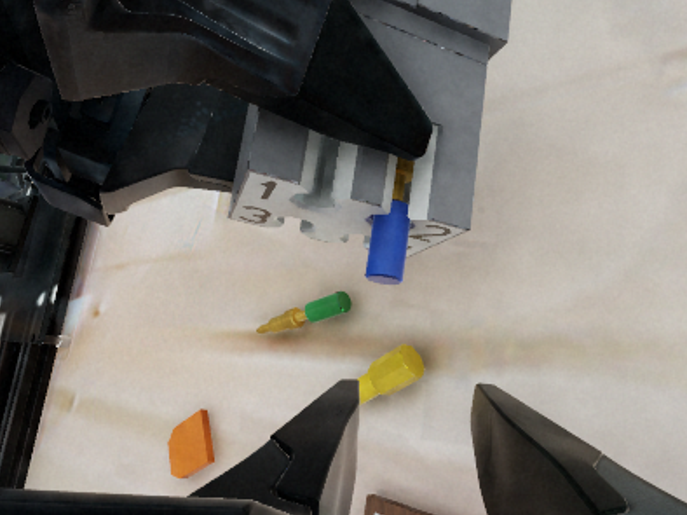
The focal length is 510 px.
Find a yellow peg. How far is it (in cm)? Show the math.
Position in the image: (370, 384)
Edges: (378, 359), (396, 391)
Apparent span = sqrt((396 - 378)**2 + (391 - 359)**2) = 37 px
Real span ~ 1.3 cm
Distance from the camera = focal length * real span / apparent span = 510 * 1.3 / 37 = 17.9 cm
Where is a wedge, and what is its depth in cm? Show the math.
Position in the image: (196, 453)
Edges: (186, 419), (194, 474)
Apparent span = sqrt((194 - 186)**2 + (474 - 419)**2) = 56 px
Real span ~ 2.9 cm
Distance from the camera = focal length * real span / apparent span = 510 * 2.9 / 56 = 26.4 cm
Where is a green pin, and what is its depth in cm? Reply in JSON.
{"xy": [312, 313], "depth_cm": 22.2}
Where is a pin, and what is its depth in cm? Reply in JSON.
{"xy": [386, 273], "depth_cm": 12.3}
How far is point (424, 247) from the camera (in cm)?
14.6
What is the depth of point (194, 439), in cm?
26.2
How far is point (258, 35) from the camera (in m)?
0.098
